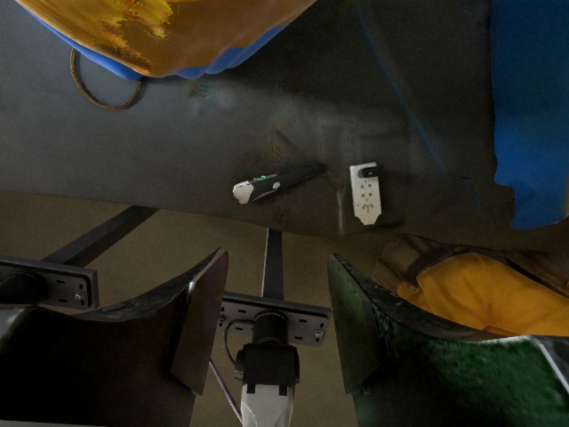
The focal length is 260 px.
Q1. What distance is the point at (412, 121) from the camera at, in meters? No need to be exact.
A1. I'd estimate 0.48 m.

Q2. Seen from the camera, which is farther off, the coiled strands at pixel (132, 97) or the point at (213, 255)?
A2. Farther: the coiled strands at pixel (132, 97)

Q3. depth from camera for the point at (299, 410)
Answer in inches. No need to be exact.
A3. 57 in.

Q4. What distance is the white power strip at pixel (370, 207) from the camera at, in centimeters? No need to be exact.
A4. It's about 52 cm away.

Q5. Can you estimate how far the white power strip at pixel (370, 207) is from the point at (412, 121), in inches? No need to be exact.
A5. About 7 in.

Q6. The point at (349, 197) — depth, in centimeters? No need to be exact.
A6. Somewhere near 54 cm.

